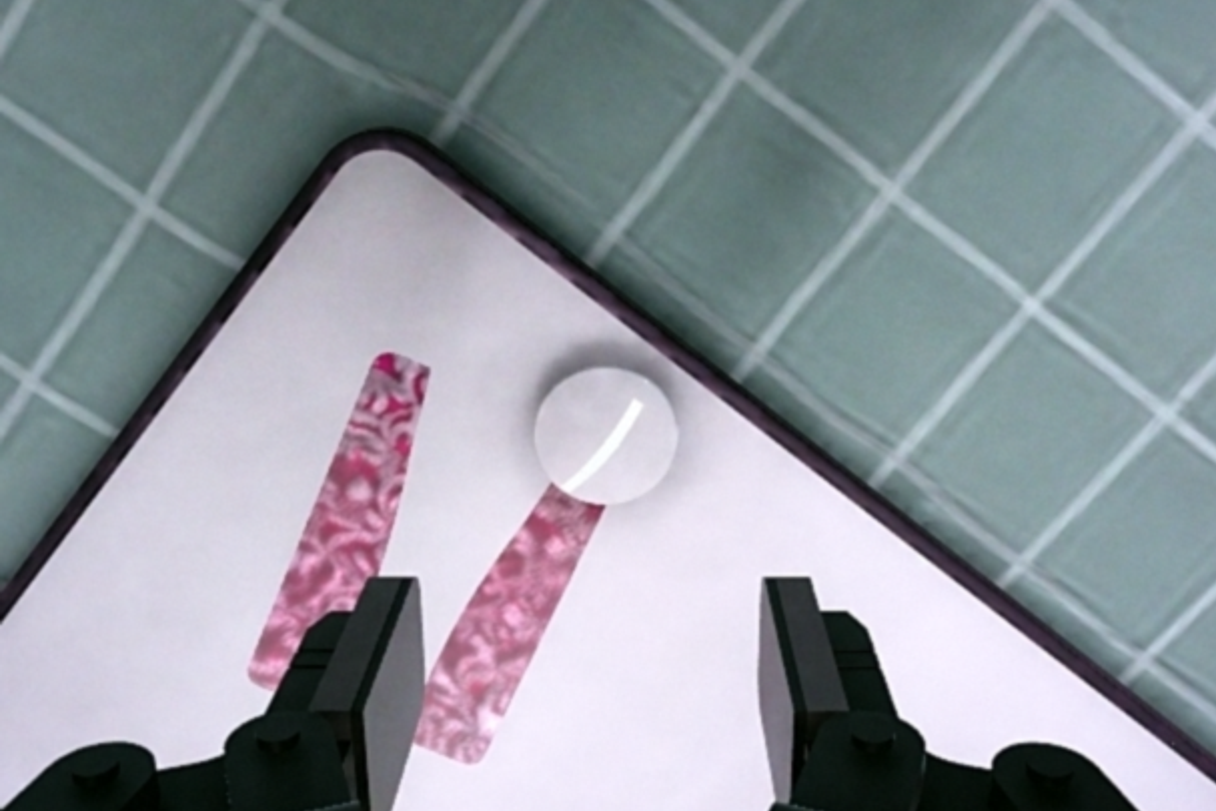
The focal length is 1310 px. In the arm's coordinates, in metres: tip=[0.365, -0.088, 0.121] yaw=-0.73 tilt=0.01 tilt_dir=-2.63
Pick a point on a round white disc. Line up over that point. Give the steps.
Round white disc: at (597, 431)
Going straight down, the gripper lands at: (605, 445)
Gap right in the picture ≈ -0.001 m
Gap up in the picture ≈ 0.003 m
Picture right, in the arm's axes = (cos(yaw), sin(yaw)) = (cos(-0.73), sin(-0.73)) = (0.745, -0.667)
Picture up, in the arm's axes = (-sin(yaw), cos(yaw)) = (0.667, 0.745)
Move = gap right · picture right + gap up · picture up = -0.001 · (0.745, -0.667) + 0.003 · (0.667, 0.745) = (0.001, 0.003) m
Target = tip + move = (0.365, -0.088) + (0.001, 0.003) = (0.366, -0.085) m
Distance to move = √(0.001² + 0.003²) = 0.003 m
Lined up to begin with (within 0.02 m)? 0.003 < 0.02, so yes
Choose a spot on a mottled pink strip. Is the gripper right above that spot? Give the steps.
Mottled pink strip: at (355, 525)
Going straight down, the gripper lands at: (605, 445)
Gap right in the picture ≈ -0.054 m
Gap up in the picture ≈ -0.024 m
Picture right, in the arm's axes = (cos(yaw), sin(yaw)) = (cos(-0.73), sin(-0.73)) = (0.745, -0.667)
Picture up, in the arm's axes = (-sin(yaw), cos(yaw)) = (0.667, 0.745)
Move = gap right · picture right + gap up · picture up = -0.054 · (0.745, -0.667) + (-0.024) · (0.667, 0.745) = (-0.056, 0.018) m
Target = tip + move = (0.365, -0.088) + (-0.056, 0.018) = (0.309, -0.070) m
Distance to move = √((-0.056)² + 0.018²) = 0.059 m
Lined up (within 0.02 m)? 0.059 ≥ 0.02, so no
